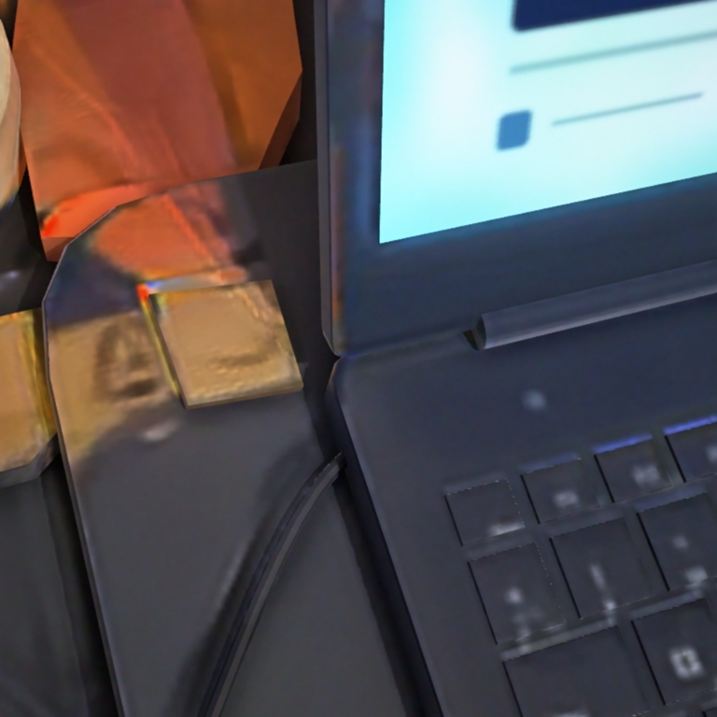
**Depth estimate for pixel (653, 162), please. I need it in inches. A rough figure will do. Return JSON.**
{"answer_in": 8}

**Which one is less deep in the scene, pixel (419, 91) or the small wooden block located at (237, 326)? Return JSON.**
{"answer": "pixel (419, 91)"}

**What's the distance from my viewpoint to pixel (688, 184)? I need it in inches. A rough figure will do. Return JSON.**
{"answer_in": 8}

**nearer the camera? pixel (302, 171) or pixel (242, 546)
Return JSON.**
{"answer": "pixel (242, 546)"}

